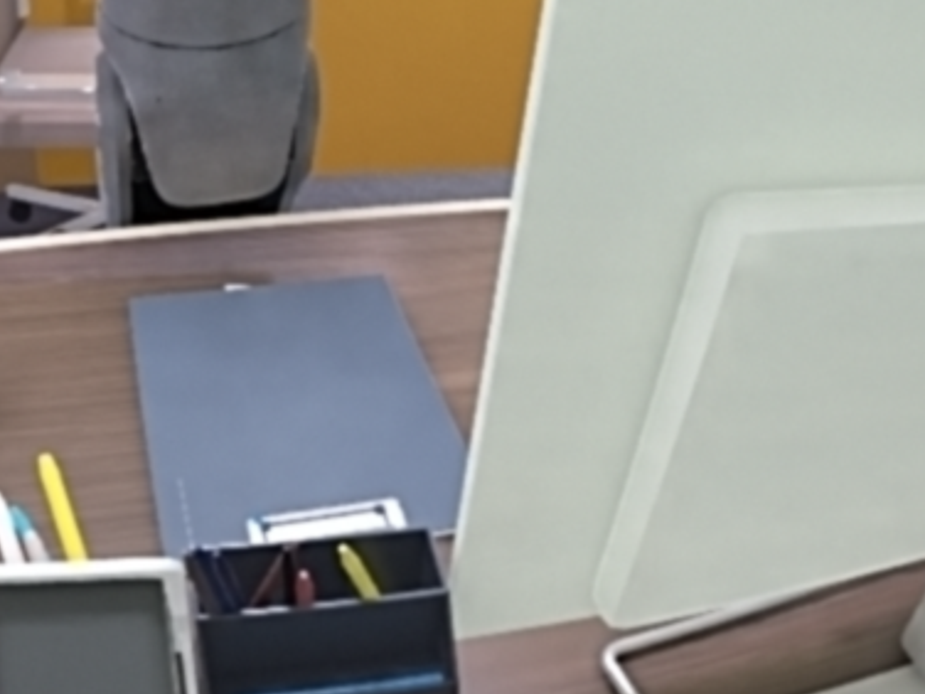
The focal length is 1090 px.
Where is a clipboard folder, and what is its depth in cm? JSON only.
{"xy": [355, 380], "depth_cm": 87.7}
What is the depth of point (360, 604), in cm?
51.3
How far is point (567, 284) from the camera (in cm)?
44.4
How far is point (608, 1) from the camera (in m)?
0.372
